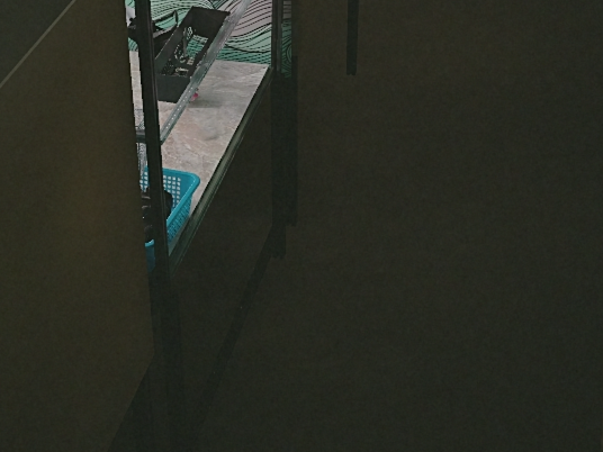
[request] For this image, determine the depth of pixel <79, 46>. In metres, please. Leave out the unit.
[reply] 2.31
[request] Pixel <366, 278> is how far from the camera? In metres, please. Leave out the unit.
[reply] 4.43
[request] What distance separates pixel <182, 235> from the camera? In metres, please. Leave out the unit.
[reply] 3.34
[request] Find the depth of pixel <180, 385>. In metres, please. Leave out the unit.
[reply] 3.32
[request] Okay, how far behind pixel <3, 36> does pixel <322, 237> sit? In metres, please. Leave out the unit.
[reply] 2.01
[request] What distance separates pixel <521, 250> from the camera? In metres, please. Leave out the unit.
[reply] 4.57
